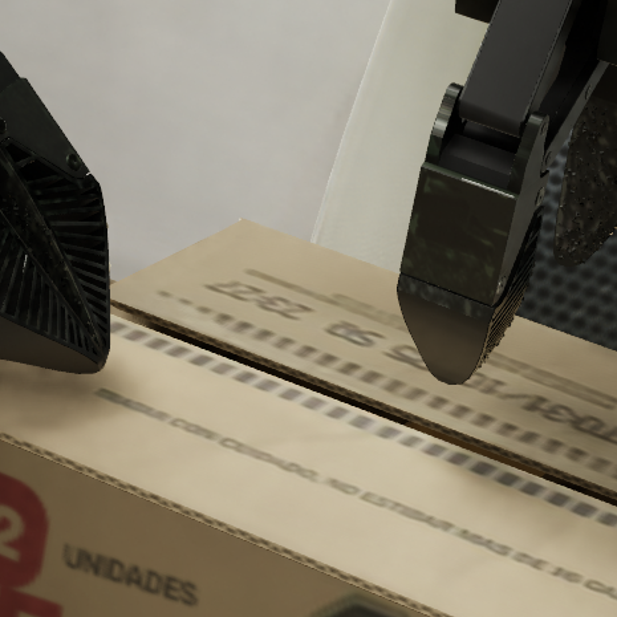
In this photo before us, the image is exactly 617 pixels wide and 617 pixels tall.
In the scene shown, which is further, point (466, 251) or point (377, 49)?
point (377, 49)

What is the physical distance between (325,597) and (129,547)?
0.180 feet

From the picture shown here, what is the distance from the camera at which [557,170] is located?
837 millimetres

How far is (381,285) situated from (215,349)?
0.249 ft

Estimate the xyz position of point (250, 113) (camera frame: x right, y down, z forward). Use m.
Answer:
(-0.028, -0.094, 1.011)

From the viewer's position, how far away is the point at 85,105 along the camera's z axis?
104.1 centimetres

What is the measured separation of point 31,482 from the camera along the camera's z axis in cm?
54.2

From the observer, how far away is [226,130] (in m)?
1.018

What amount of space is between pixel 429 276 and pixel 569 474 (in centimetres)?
8.1

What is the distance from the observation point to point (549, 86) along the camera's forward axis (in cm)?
54.2

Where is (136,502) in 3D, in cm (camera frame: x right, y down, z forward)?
(-4.3, 4.9, 52.9)

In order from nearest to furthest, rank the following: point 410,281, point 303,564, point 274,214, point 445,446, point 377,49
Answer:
point 303,564 < point 410,281 < point 445,446 < point 377,49 < point 274,214

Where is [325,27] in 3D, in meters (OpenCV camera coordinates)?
(0.008, -0.132, 0.986)

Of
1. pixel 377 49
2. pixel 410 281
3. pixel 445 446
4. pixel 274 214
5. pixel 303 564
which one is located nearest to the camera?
pixel 303 564

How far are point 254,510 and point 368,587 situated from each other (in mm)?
40

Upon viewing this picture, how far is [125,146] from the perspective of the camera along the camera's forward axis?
104.0 cm

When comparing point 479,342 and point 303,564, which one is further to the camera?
point 479,342

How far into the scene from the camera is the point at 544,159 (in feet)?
1.776

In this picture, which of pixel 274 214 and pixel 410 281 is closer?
pixel 410 281

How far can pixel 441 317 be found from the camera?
555 millimetres

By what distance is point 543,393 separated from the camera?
0.639m

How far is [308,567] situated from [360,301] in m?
0.179

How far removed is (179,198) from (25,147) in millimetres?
477
